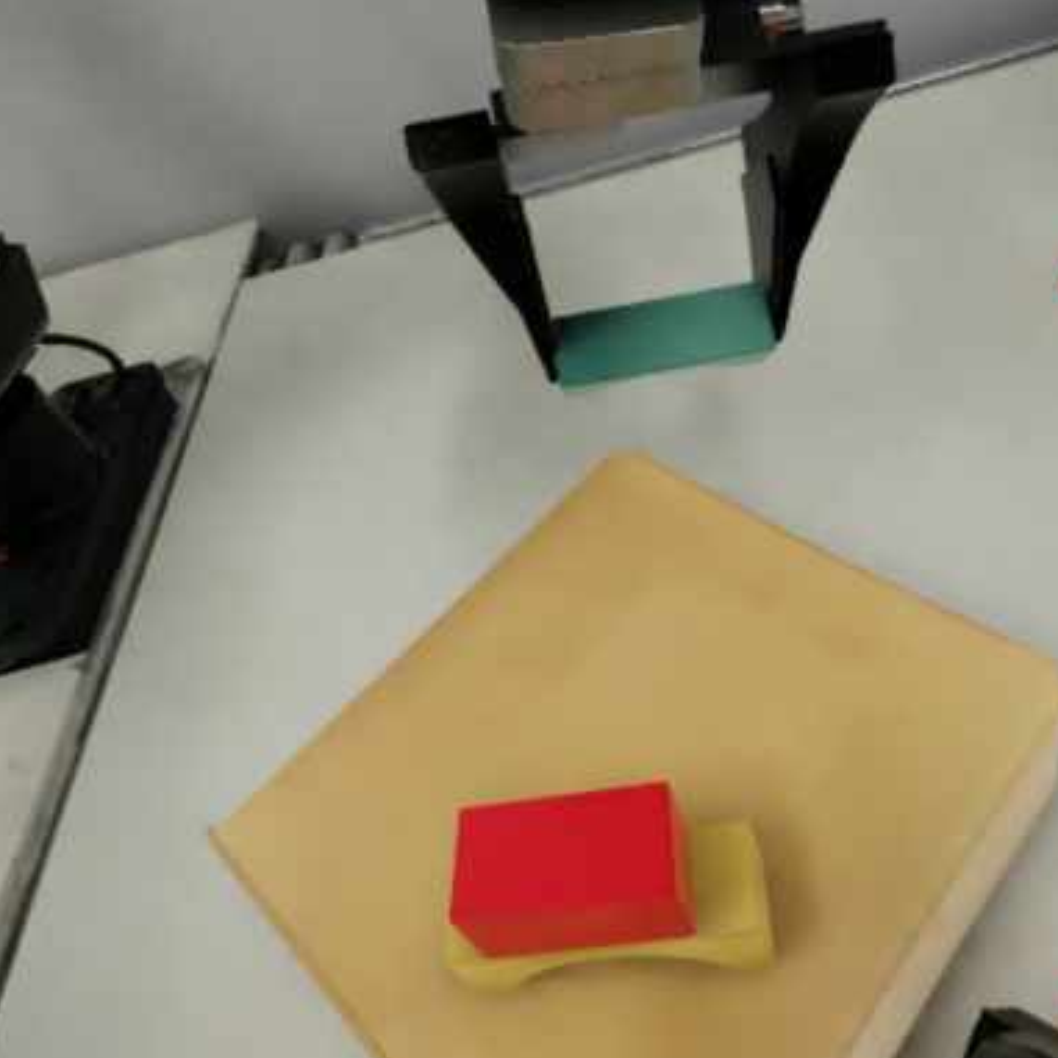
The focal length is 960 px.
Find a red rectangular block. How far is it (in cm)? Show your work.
Pixel: (567, 867)
Edges: (453, 884), (688, 858)
Size in the image = sqrt((688 - 453)^2 + (884 - 858)^2) = 236 px
Physical size: about 5.3 cm
Distance from the camera = focal length * physical size / size in the image = 960 * 5.3 / 236 = 21.6 cm
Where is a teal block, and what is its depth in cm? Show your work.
Pixel: (717, 329)
Edges: (556, 359), (769, 319)
Size in the image = sqrt((769 - 556)^2 + (359 - 319)^2) = 217 px
Physical size: about 7.4 cm
Distance from the camera = focal length * physical size / size in the image = 960 * 7.4 / 217 = 32.7 cm
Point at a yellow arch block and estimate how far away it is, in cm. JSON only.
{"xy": [737, 901], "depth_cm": 21.9}
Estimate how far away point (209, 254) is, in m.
0.70
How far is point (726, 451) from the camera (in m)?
0.44
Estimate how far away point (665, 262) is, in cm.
56.4
